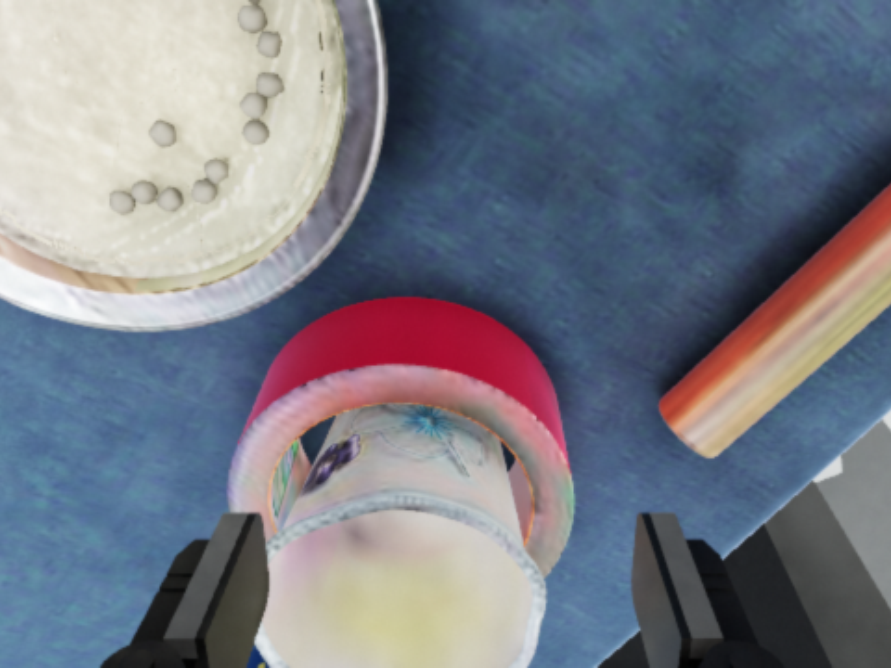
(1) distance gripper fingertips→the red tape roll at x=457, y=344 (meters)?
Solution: 0.079 meters.
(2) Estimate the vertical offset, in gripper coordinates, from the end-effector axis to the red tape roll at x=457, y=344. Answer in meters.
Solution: 0.011 meters up.
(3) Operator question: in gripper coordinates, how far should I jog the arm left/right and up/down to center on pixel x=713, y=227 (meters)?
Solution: 0.077 meters to the right, 0.038 meters up.
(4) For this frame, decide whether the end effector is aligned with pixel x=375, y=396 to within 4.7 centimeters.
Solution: Yes.
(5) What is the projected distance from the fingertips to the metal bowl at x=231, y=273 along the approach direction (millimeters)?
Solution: 63 millimeters.
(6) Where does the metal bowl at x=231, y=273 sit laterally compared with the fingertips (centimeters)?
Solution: 5.8 centimeters to the left.
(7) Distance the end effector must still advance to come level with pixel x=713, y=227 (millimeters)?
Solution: 104 millimeters.
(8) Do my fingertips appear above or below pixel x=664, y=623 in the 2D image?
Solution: Above.
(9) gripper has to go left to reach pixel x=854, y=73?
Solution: No.
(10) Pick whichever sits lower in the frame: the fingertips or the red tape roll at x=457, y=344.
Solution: The fingertips.
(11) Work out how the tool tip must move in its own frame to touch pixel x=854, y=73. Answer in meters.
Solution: 0.110 meters to the right, 0.083 meters up, 0.100 meters forward.
